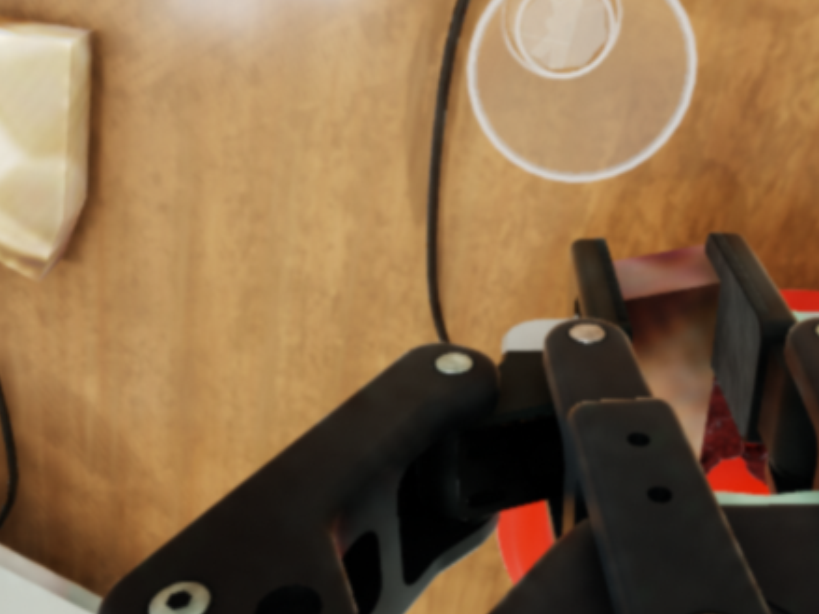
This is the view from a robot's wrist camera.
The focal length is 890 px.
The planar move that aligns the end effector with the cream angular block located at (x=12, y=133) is 15.6cm to the left and 0.6cm up.
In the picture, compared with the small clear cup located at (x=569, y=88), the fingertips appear lower.
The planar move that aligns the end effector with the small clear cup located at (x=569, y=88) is 1.0cm to the left and 1.8cm up.
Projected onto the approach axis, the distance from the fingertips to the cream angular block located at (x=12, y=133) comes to 7.7cm.
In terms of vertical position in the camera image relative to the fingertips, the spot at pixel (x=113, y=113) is further up.
